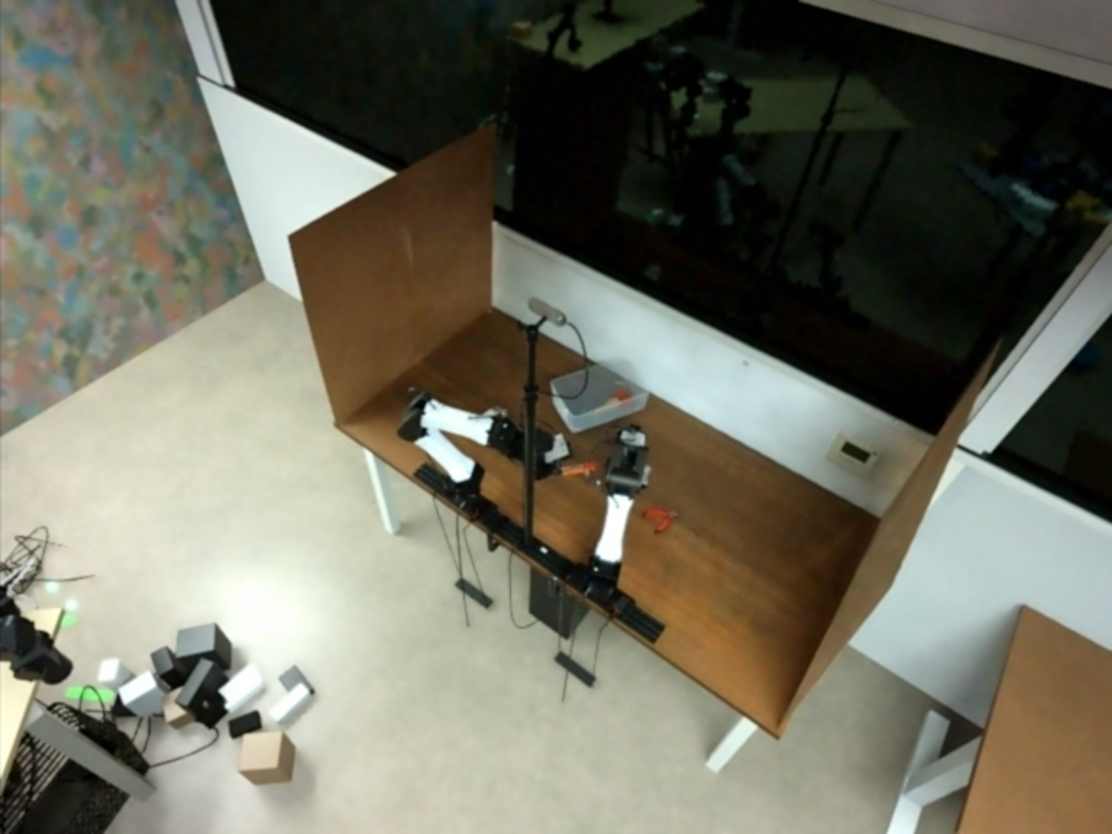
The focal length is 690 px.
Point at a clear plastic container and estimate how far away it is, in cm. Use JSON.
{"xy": [627, 375], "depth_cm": 247.1}
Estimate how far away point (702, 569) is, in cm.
201.9
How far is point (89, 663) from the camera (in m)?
2.481
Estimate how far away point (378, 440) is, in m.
2.272
